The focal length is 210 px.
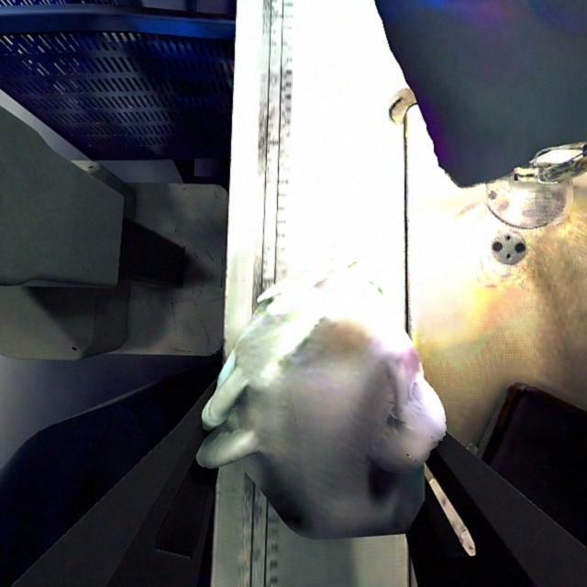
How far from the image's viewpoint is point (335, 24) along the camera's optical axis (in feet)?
0.524

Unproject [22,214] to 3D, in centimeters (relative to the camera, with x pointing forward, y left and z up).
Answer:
(23.2, 29.8, 8.7)

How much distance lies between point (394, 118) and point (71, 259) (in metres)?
0.404

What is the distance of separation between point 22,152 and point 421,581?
1.488 feet

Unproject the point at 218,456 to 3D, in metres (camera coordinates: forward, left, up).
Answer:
(0.078, 0.028, -0.060)

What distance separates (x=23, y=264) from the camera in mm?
233

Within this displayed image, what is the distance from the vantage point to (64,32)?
0.323m

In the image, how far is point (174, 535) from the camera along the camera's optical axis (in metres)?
0.078

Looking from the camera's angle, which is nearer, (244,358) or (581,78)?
(244,358)

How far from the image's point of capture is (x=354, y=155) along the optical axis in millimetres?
153

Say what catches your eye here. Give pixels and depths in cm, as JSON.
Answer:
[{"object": "blue crate", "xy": [137, 93], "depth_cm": 41.2}]

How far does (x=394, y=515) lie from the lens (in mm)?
76

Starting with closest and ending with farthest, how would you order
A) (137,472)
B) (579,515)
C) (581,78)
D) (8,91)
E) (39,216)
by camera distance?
(137,472), (579,515), (581,78), (39,216), (8,91)

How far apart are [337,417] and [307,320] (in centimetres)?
3.7

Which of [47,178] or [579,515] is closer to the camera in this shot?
[579,515]

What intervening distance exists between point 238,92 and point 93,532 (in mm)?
230

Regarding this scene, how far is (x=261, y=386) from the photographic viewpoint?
0.257 ft

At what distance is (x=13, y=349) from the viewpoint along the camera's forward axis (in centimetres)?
47.4
